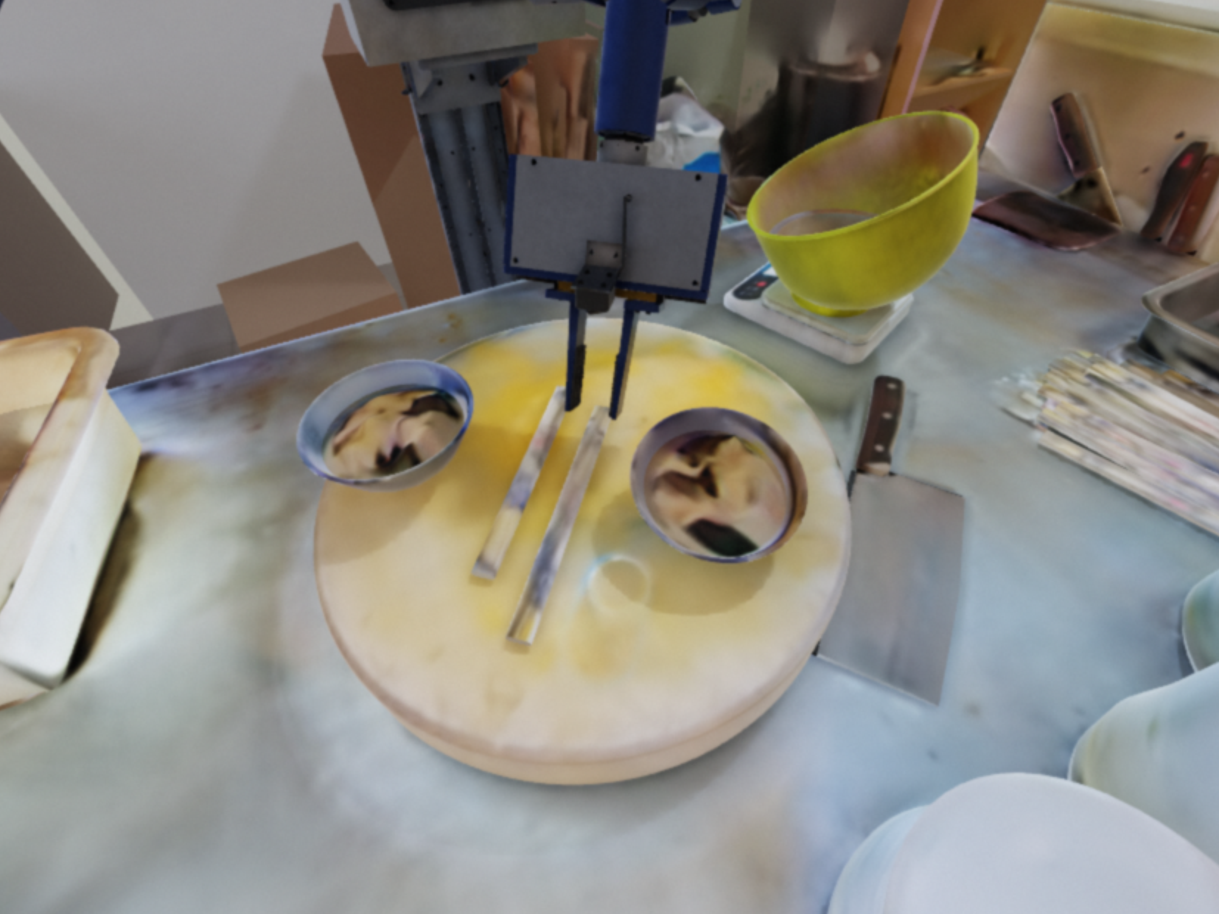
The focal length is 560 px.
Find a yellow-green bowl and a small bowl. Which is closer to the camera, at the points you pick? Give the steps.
Yellow-green bowl: pixel (913, 224), depth ≈ 48.2 cm
Small bowl: pixel (364, 447), depth ≈ 42.6 cm
Depths: 42.6 < 48.2
Answer: small bowl
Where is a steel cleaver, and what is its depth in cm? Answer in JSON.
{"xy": [910, 574], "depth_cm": 44.3}
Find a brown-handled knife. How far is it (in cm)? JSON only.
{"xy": [1213, 193], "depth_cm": 70.6}
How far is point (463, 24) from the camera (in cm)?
67.6
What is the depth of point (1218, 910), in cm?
22.5
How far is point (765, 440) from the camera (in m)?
0.425
